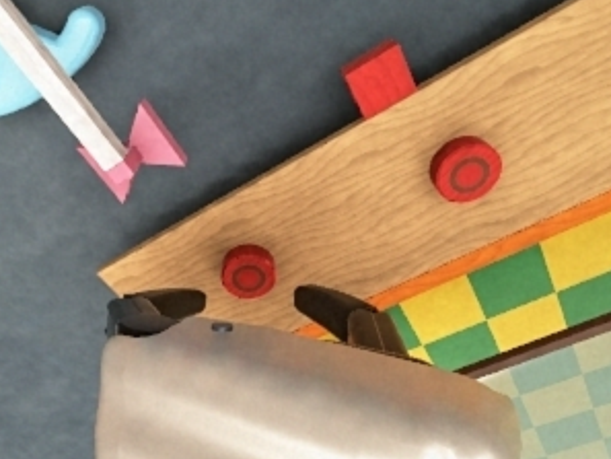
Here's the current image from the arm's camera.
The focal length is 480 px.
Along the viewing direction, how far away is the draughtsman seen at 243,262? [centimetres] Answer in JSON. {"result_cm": 21.7}
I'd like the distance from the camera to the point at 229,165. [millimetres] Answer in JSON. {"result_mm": 248}
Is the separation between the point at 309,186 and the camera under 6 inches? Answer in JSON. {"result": false}
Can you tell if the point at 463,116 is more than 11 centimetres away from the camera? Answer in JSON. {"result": true}
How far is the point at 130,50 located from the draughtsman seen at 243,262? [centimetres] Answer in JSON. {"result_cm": 10.9}
